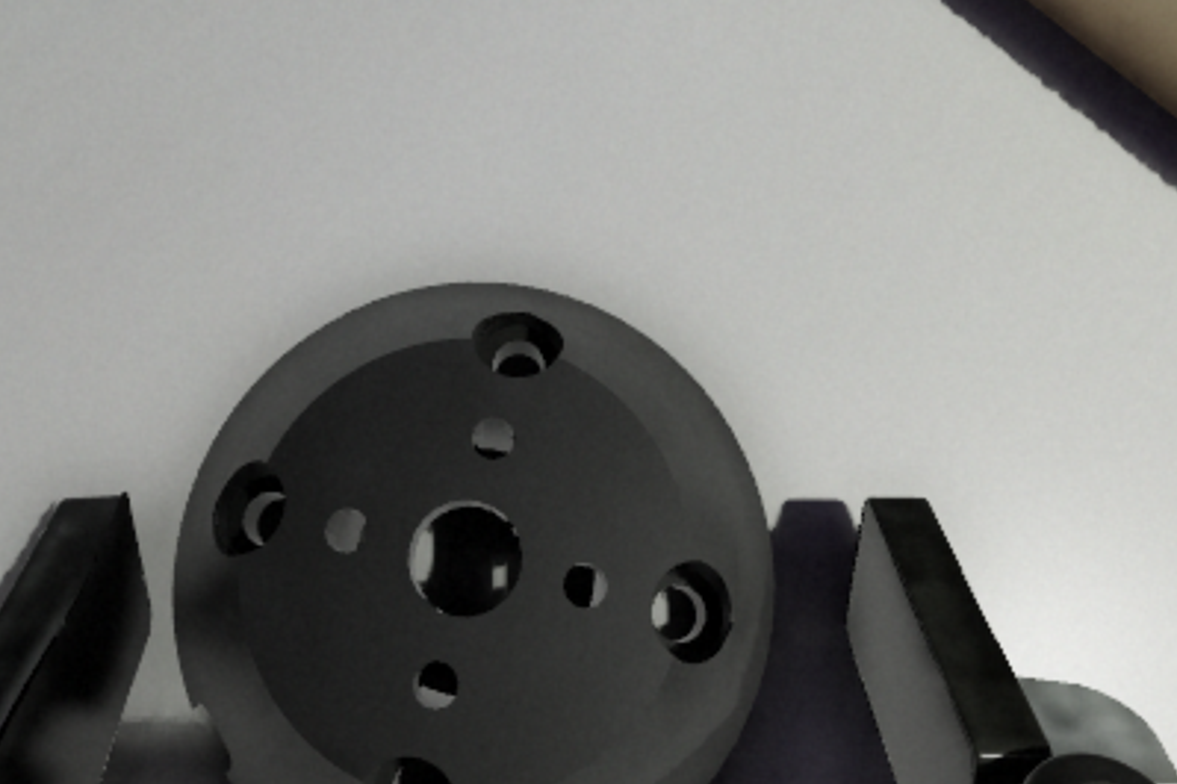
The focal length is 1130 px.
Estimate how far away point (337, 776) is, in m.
0.11
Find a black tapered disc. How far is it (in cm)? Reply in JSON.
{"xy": [570, 711], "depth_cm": 11.2}
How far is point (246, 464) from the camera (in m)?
0.13
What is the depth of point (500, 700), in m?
0.11
